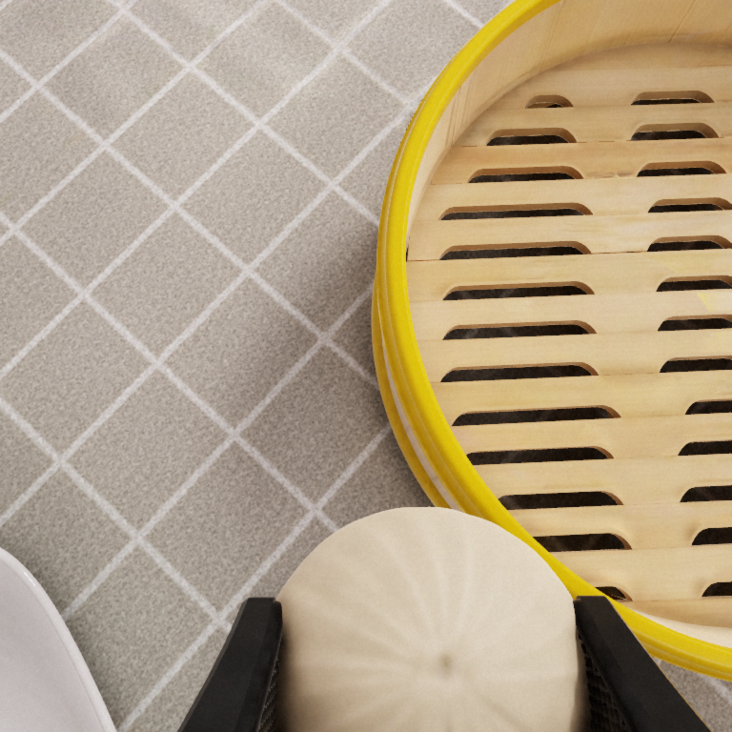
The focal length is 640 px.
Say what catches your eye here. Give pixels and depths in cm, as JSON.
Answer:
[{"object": "bamboo steamer basket", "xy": [498, 67], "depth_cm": 20.7}]

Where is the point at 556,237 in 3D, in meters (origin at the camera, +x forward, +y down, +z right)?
(0.216, -0.043, 0.065)

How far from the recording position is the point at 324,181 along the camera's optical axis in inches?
9.72

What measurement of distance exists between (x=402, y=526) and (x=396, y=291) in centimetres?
8.3

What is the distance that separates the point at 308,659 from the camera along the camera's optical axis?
8.8cm

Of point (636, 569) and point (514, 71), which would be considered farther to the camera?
point (514, 71)

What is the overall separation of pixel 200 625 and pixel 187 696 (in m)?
0.022

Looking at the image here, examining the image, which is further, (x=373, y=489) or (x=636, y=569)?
(x=373, y=489)

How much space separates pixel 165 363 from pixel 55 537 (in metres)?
0.069

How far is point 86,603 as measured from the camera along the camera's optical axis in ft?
0.700

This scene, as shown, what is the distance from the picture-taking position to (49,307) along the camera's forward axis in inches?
9.26

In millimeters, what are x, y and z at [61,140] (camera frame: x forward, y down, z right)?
(250, -89, -120)

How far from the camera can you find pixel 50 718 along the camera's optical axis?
0.197 metres

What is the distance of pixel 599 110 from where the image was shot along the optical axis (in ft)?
0.742

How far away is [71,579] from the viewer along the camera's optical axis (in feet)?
0.705

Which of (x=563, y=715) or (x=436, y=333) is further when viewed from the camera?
(x=436, y=333)

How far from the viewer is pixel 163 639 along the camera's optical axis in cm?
21.1

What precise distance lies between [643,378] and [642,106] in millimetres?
99
